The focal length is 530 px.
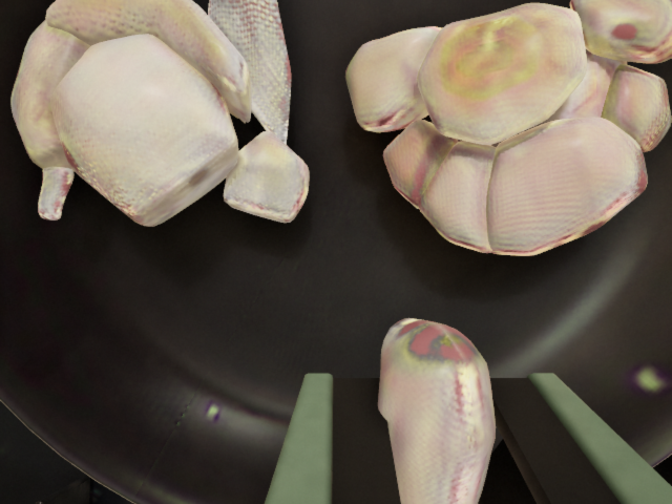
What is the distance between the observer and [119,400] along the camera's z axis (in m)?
0.125

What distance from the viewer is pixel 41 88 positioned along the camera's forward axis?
9.7cm

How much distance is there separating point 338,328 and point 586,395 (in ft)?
0.208

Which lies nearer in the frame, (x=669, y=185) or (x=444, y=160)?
(x=444, y=160)

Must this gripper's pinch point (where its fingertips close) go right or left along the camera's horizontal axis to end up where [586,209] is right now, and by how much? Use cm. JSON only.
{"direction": "right", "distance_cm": 3.1}

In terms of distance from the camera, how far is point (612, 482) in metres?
0.060

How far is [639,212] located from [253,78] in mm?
98

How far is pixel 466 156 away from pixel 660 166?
0.060 meters

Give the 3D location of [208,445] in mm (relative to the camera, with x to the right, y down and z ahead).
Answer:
(-32, 48, 130)

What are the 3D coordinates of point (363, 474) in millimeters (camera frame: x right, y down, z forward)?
(3, 26, 62)

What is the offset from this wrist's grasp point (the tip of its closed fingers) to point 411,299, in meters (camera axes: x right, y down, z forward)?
(0.004, -0.018, 0.053)

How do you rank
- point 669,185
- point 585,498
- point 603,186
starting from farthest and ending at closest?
point 669,185 > point 603,186 > point 585,498

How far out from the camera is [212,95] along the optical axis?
0.097m

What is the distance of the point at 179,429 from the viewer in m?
0.129

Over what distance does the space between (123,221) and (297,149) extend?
4.7 cm

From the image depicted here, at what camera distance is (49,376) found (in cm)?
11.7

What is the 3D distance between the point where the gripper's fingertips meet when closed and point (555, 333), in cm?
6.8

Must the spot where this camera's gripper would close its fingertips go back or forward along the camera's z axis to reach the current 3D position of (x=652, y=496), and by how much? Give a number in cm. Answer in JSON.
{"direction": "back", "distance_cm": 2.8}

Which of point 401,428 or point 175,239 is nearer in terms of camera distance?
point 401,428

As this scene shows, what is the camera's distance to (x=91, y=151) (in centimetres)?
9.2

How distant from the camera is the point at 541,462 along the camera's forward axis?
0.209 feet

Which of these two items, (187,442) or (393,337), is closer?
(393,337)

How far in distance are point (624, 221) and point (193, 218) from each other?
0.108m

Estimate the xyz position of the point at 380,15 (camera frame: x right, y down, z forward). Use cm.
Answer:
(1.0, -5.4, 12.1)

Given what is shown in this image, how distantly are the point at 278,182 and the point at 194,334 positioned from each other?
5.4cm

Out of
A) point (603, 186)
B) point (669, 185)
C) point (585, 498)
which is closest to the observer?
point (585, 498)

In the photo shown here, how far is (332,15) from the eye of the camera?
0.121 m
